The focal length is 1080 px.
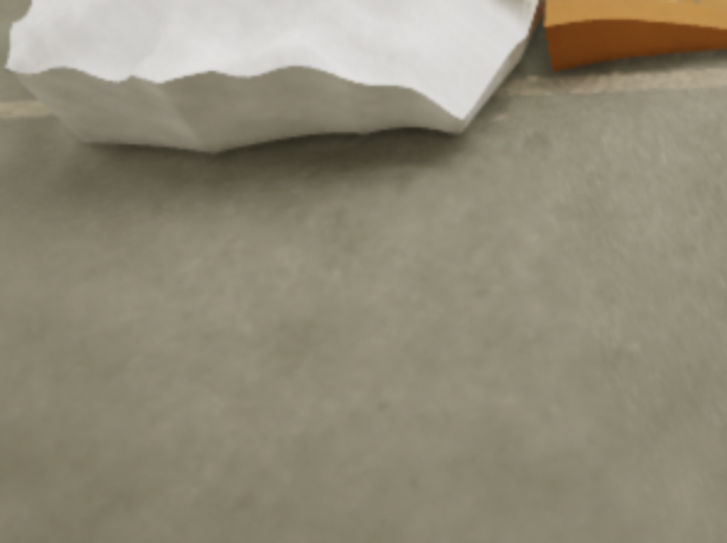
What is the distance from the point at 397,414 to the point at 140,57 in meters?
0.71

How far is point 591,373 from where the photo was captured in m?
1.54

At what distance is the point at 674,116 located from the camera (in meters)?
1.76

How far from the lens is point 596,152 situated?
1.75 metres

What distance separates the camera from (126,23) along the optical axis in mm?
1736

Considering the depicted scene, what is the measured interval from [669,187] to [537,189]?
8.22 inches

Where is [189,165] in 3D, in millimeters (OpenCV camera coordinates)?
(-301, -186, 1887)

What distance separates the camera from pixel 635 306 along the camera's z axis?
158.3cm

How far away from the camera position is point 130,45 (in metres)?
1.74

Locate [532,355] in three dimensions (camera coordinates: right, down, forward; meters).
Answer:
(0.248, 0.123, 1.570)

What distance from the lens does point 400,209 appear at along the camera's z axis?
1.76 meters

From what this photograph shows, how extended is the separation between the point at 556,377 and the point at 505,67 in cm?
56.3

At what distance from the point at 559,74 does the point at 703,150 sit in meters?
0.29

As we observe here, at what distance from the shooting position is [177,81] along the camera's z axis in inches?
66.26

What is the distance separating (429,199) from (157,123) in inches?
18.85

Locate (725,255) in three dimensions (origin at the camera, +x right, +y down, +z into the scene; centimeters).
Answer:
(54.7, -2.4, 160.1)

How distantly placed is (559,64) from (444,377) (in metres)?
0.62

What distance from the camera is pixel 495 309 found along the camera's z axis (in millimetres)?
1623
